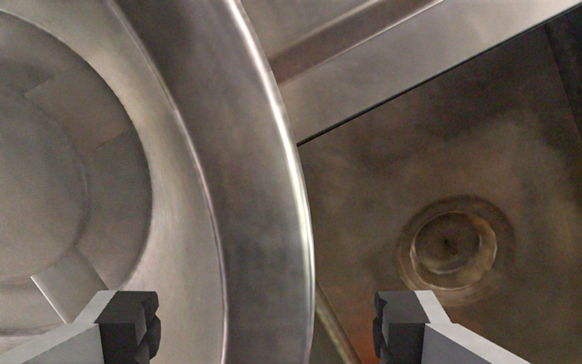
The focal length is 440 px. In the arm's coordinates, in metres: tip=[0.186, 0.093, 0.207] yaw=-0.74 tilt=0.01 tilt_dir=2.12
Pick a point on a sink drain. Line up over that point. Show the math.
Sink drain: at (461, 250)
Going straight down, the gripper lands at: (287, 133)
Error right in the image ≈ 0.180 m
Error up in the image ≈ -0.126 m
Image right, in the arm's axes = (cos(yaw), sin(yaw)) = (cos(-0.74), sin(-0.74)) = (0.738, -0.674)
Image up, in the arm's axes = (-sin(yaw), cos(yaw)) = (0.674, 0.738)
Move = error right × image right + error up × image up = 0.180 × (0.738, -0.674) + (-0.126) × (0.674, 0.738) = (0.048, -0.214) m
Target = tip + move = (0.186, 0.093) + (0.048, -0.214) = (0.234, -0.121) m
Length of the move = √(0.048² + (-0.214)²) = 0.219 m
Lined up already (within 0.02 m)? 0.219 ≥ 0.02, so no
